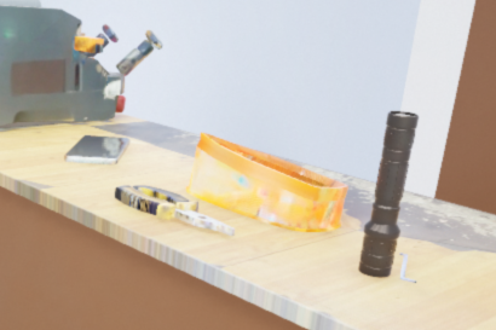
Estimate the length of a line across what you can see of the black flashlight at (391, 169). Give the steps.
Physical size ~ 15.2 cm
Edges: (374, 276), (401, 111)
Apparent size = sqrt((401 - 374)**2 + (276 - 111)**2) = 167 px
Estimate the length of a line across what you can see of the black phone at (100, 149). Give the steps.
Physical size ~ 7.9 cm
Edges: (71, 148), (125, 151)
Apparent size = sqrt((125 - 71)**2 + (151 - 148)**2) = 54 px
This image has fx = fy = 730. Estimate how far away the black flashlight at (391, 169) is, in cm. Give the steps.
Distance from the camera = focal length * physical size / apparent size = 730 * 15.2 / 167 = 66.4 cm
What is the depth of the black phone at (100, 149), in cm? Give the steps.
Distance from the camera = focal length * physical size / apparent size = 730 * 7.9 / 54 = 106.8 cm
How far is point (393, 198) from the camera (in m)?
0.66
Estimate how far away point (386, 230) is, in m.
0.67
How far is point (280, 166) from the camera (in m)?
0.92
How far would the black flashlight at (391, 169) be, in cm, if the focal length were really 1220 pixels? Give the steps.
Distance from the camera = focal length * physical size / apparent size = 1220 * 15.2 / 167 = 111.0 cm
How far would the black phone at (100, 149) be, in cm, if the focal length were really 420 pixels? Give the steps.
Distance from the camera = focal length * physical size / apparent size = 420 * 7.9 / 54 = 61.4 cm
